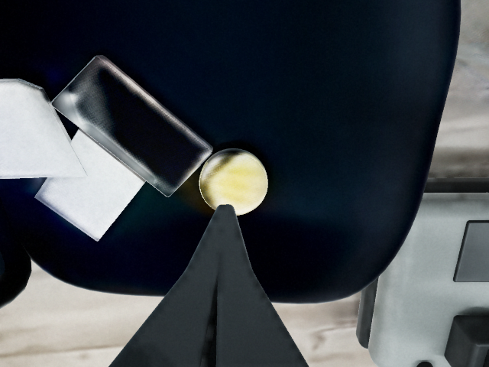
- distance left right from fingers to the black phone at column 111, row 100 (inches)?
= left by 5.4
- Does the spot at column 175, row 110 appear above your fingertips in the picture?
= yes
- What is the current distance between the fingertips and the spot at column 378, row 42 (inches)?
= 13.5
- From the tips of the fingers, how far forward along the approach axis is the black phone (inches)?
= 10.0
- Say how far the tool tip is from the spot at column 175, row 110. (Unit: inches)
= 12.2
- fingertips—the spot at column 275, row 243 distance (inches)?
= 14.1
